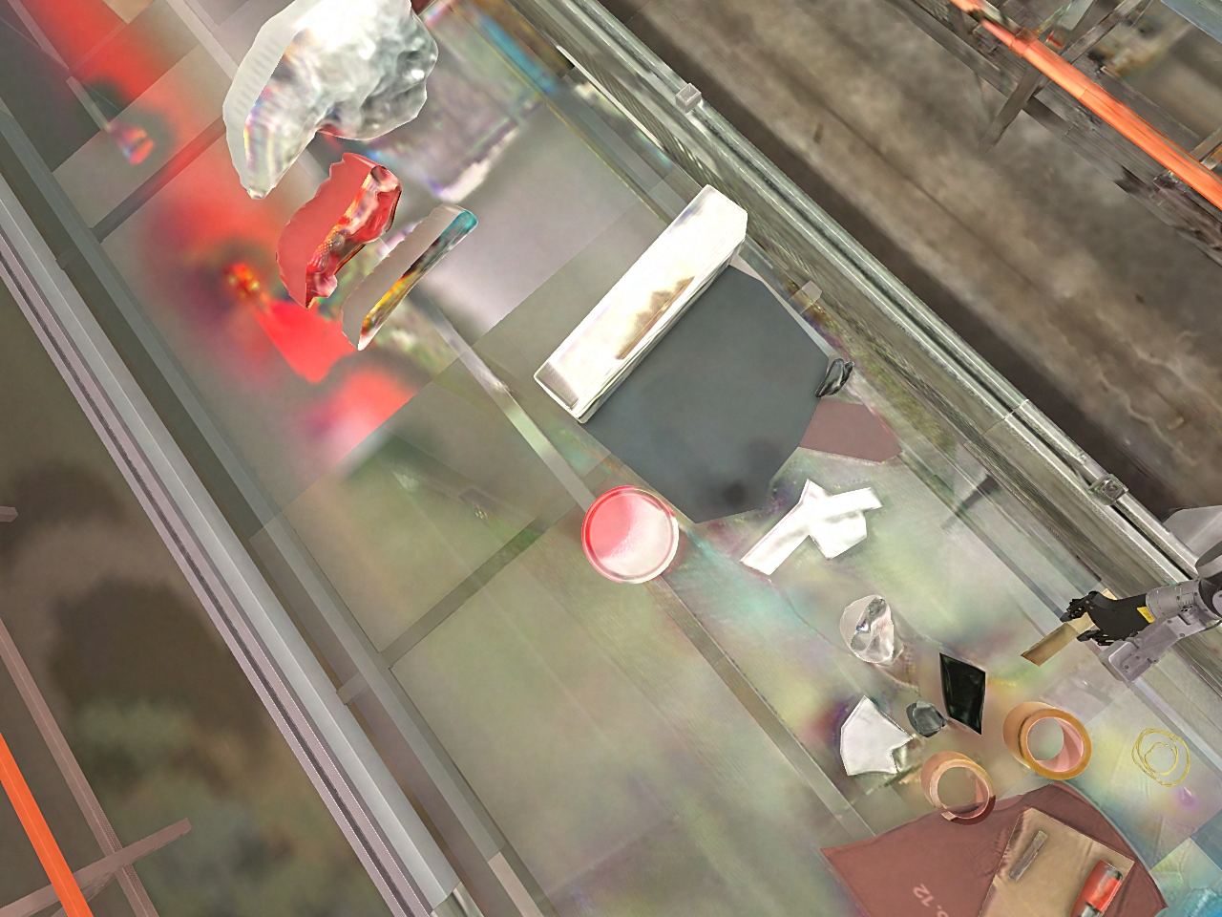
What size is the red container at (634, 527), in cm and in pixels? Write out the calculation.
Real size ≈ 15.3 cm
Edges: (630, 486), (630, 583)
Size in the image = 583 − 486 = 97 px
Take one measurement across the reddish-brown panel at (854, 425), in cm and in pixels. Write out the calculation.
Real size ≈ 10.1 cm
Edges: (849, 456), (859, 404)
Size in the image = √((859 − 849)² + (456 − 404)²) = 53 px
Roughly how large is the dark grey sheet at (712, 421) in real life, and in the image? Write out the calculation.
Real size ≈ 42.4 cm
Edges: (650, 485), (803, 328)
Size in the image = √((803 − 650)² + (485 − 328)²) = 219 px
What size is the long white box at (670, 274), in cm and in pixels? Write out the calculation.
Real size ≈ 48.4 cm
Edges: (556, 401), (735, 204)
Size in the image = √((735 − 556)² + (401 − 204)²) = 266 px
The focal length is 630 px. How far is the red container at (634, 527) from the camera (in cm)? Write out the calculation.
Distance from the camera = focal length × real size / size in the image = 630 × 15.3 / 97 = 99.4 cm
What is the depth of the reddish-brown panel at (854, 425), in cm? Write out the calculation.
Distance from the camera = focal length × real size / size in the image = 630 × 10.1 / 53 = 120.1 cm
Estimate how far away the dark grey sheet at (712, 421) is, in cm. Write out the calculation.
Distance from the camera = focal length × real size / size in the image = 630 × 42.4 / 219 = 122.0 cm
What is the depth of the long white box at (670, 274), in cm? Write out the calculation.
Distance from the camera = focal length × real size / size in the image = 630 × 48.4 / 266 = 114.6 cm
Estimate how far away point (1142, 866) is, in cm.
99.2
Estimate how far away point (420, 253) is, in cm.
126.7
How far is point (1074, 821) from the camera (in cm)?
101.5
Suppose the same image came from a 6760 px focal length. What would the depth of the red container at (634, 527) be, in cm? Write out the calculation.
Distance from the camera = focal length × real size / size in the image = 6760 × 15.3 / 97 = 1066.3 cm
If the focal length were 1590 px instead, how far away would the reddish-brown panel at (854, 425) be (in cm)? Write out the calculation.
Distance from the camera = focal length × real size / size in the image = 1590 × 10.1 / 53 = 303.0 cm
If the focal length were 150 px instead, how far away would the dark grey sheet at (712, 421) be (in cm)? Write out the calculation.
Distance from the camera = focal length × real size / size in the image = 150 × 42.4 / 219 = 29.0 cm
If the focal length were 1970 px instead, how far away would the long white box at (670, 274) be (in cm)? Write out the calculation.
Distance from the camera = focal length × real size / size in the image = 1970 × 48.4 / 266 = 358.5 cm
